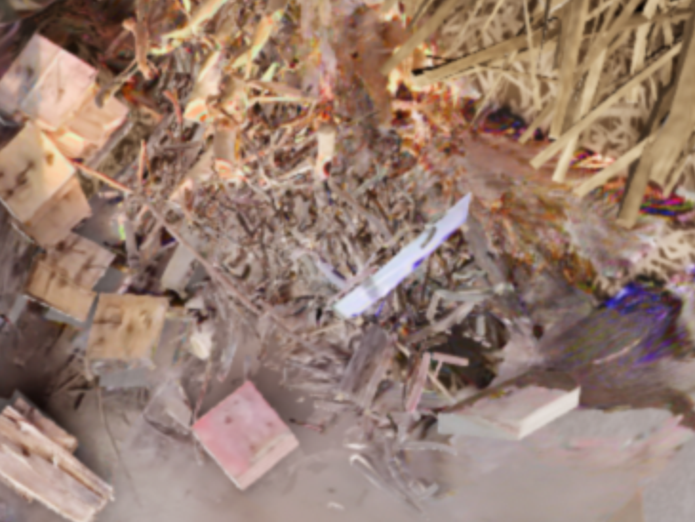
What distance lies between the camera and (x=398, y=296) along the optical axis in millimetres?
4361

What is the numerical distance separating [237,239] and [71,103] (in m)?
0.257

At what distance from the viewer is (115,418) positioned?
14.704 ft

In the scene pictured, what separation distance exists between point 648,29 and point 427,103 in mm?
276

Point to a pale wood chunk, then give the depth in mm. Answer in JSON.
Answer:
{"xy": [71, 488], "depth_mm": 4404}

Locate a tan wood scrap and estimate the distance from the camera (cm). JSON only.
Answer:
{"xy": [136, 334], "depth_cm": 445.3}

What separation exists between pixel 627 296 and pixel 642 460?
0.656 ft

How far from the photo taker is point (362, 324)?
4.423m

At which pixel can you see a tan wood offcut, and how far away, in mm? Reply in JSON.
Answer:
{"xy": [39, 170], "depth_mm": 4409}

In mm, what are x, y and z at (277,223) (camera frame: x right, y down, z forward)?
(-85, -45, 4534)

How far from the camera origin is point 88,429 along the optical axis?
176.28 inches

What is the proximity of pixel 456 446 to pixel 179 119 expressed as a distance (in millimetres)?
507

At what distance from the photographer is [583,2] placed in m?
4.312

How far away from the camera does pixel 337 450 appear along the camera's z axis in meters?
4.460

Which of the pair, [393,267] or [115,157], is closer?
[393,267]

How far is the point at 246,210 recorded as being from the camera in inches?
179.13

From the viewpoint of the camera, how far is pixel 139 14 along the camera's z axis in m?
4.466

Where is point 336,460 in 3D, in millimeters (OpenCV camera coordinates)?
(-14, 236, 4456)
